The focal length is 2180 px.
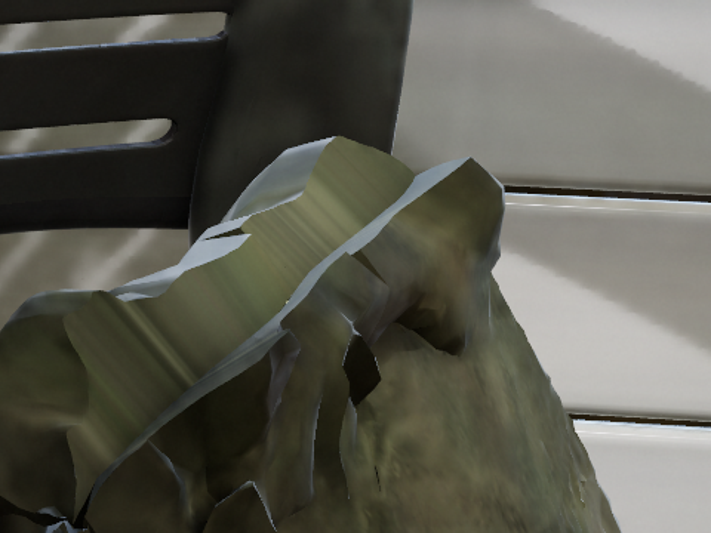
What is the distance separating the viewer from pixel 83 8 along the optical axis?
0.521m

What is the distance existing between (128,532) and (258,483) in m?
0.022

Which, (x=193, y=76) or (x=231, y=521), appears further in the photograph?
(x=193, y=76)

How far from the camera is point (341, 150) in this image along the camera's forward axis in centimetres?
38.8

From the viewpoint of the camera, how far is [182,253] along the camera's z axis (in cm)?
70.6

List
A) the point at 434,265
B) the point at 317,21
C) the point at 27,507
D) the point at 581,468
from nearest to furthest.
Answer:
the point at 27,507, the point at 434,265, the point at 581,468, the point at 317,21

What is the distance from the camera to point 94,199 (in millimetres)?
542

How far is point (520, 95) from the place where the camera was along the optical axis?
0.684 m

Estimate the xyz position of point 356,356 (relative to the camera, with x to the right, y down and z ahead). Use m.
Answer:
(0.000, 0.014, 0.335)

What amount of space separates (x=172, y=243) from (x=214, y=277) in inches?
14.54

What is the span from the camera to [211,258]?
1.125 feet

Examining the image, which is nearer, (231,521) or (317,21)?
(231,521)

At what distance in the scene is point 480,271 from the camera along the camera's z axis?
15.00 inches

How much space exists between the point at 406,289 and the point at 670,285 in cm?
35.2

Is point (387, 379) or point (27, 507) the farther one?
point (387, 379)

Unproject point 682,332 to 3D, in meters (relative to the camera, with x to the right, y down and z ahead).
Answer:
(0.104, 0.021, 0.692)

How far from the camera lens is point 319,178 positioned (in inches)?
14.85

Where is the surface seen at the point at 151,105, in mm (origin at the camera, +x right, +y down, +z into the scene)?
(-50, -40, 538)

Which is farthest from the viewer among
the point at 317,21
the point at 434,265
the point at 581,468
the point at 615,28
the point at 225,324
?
the point at 615,28

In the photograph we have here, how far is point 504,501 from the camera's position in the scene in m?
0.367

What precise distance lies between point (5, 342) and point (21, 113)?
216 millimetres

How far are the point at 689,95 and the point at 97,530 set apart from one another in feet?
1.374
